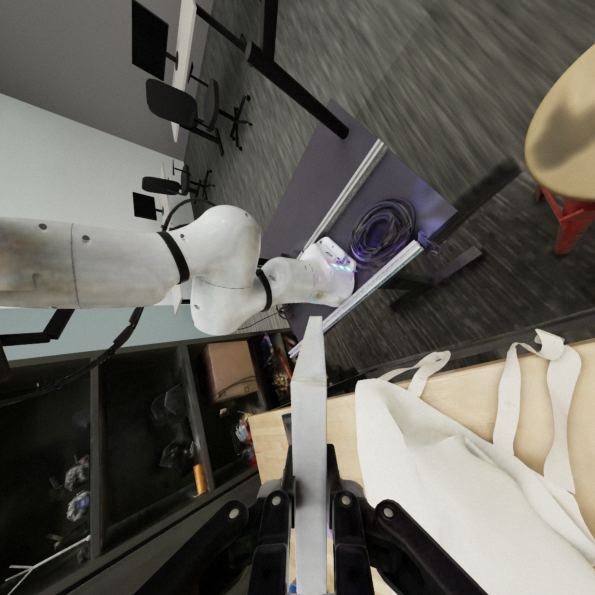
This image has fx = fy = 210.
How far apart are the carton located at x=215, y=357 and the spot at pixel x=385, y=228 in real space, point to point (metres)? 1.168 metres.
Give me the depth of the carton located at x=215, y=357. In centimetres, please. 127.5 centimetres.
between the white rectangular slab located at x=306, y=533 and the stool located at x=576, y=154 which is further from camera The stool.
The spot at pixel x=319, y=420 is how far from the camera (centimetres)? 10.5 centimetres.
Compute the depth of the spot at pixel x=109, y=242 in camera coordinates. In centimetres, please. 29.1 centimetres.
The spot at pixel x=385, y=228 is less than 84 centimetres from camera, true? Yes.
